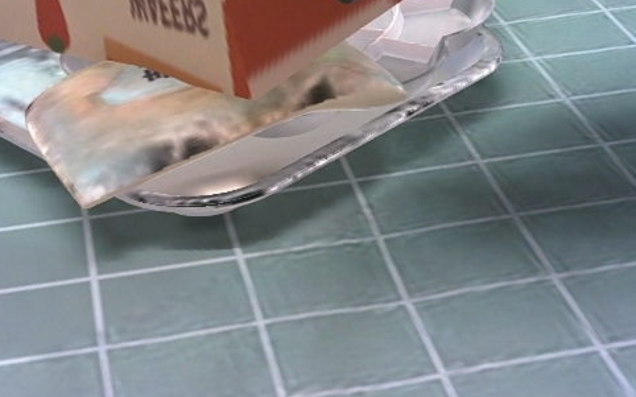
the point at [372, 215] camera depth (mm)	470
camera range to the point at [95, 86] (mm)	495
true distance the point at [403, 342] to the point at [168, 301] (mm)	75
